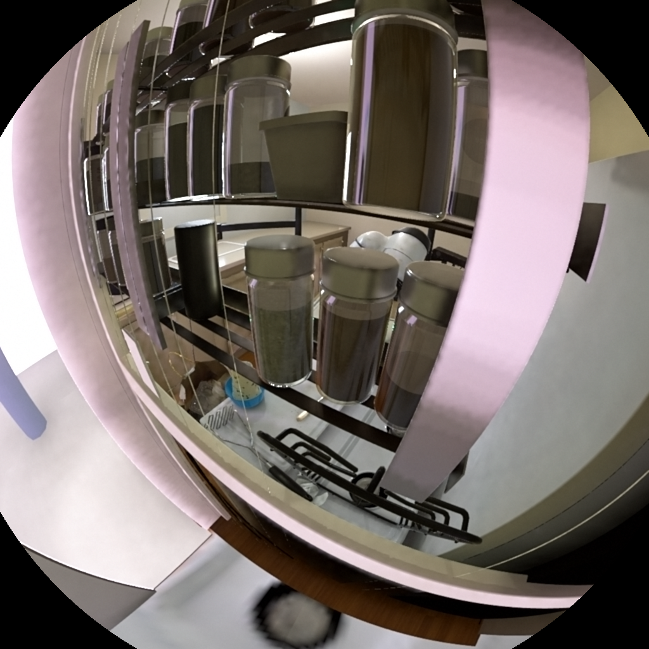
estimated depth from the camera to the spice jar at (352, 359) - 14.6 cm
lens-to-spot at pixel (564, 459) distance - 14.3 cm
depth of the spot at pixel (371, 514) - 48.9 cm
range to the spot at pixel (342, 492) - 54.3 cm
